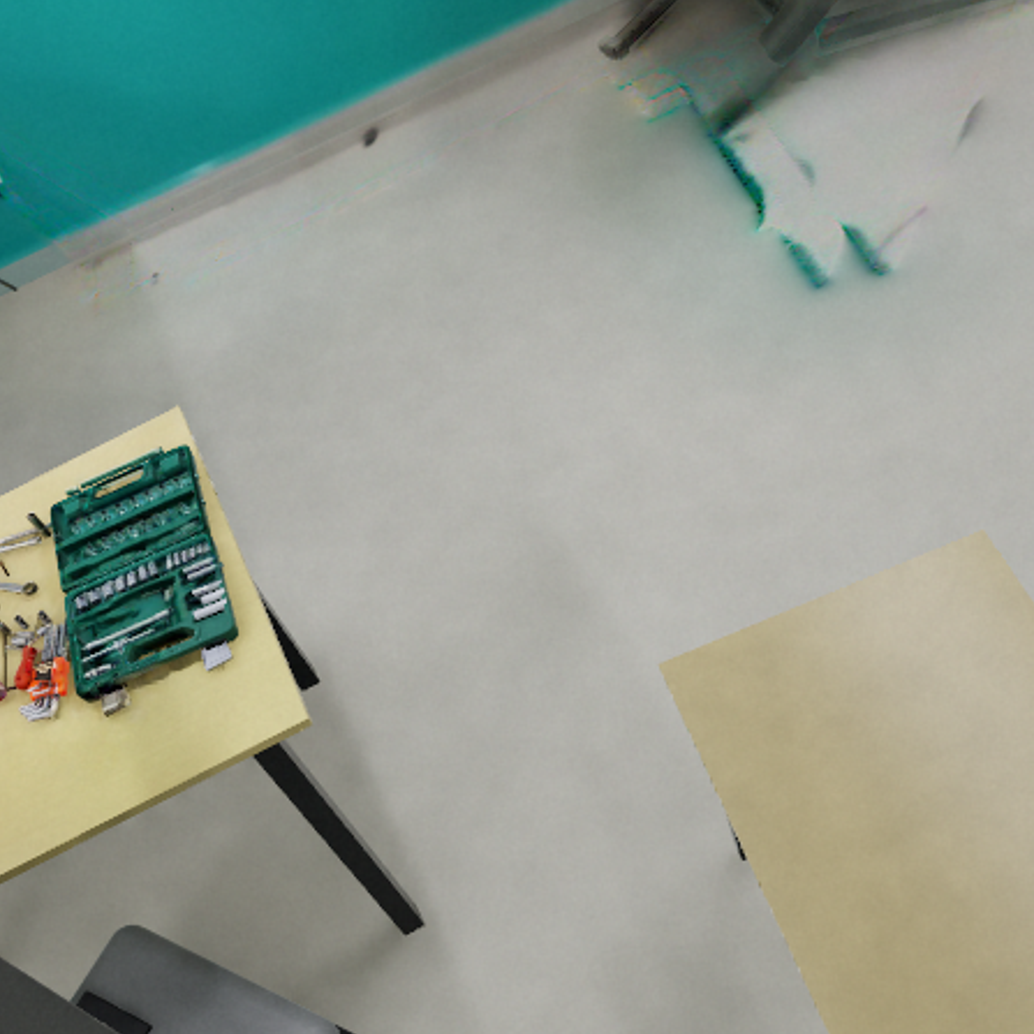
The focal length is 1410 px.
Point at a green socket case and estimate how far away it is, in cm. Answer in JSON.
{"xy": [163, 505], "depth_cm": 212.3}
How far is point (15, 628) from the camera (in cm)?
209.7
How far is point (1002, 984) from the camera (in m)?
1.613
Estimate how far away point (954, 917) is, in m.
1.667
